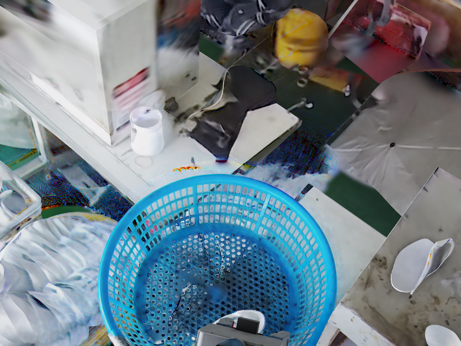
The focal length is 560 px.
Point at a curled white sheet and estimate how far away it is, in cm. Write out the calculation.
Position in the image: (420, 252)
Edge pixels: (392, 286), (438, 241)
Size in the image = sqrt((438 - 392)^2 + (286 - 241)^2) = 64 px
Real size: about 11.1 cm
Distance = focal length * real size / size in the image = 560 * 11.1 / 64 = 97.1 cm
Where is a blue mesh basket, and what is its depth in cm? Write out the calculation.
Position in the image: (216, 289)
Edge pixels: (100, 259), (333, 259)
Size in the image = 333 - 100 = 233 px
Real size: about 53.2 cm
Distance = focal length * real size / size in the image = 560 * 53.2 / 233 = 127.9 cm
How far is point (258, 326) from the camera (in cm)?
107.6
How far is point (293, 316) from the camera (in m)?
1.35
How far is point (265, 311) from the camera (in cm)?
134.7
